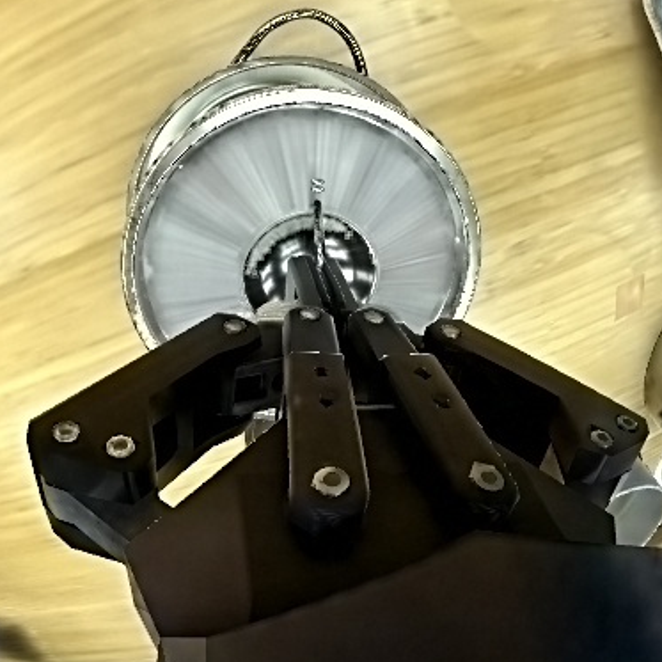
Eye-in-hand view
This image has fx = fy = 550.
(1) need distance pixel [32, 543] to pixel [18, 366]
Measure in cm.
Solution: ~18.0 cm
(2) From the camera, how far is pixel [410, 0] in cm?
Solution: ~21.4 cm
(3) I want to know how far pixel [23, 110] is from the camera. Measure in cm.
Solution: ~20.6 cm
(4) Camera distance of pixel [137, 394] in cm?
Solution: ~9.4 cm
(5) Let me know the depth of pixel [32, 543]. Measure in cm.
Solution: ~36.1 cm
(6) Ranking pixel [293, 522] and pixel [18, 366] by distance from the camera, which comes out farther?
Solution: pixel [18, 366]
